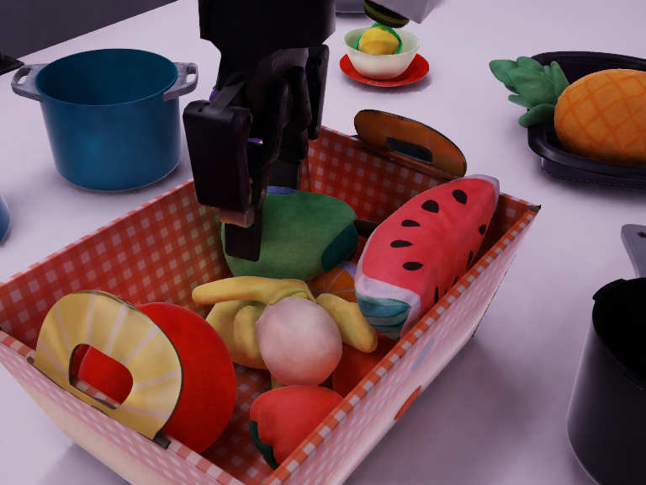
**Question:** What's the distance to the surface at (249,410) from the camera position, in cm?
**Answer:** 43.0 centimetres

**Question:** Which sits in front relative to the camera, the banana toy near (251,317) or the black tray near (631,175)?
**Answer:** the banana toy

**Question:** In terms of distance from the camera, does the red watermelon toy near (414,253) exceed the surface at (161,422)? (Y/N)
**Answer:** Y

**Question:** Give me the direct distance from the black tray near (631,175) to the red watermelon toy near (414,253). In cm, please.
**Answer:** 30.1 centimetres

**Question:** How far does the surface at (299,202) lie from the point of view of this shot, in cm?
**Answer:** 44.5 centimetres

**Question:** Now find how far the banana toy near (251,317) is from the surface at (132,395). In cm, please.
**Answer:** 12.6 centimetres

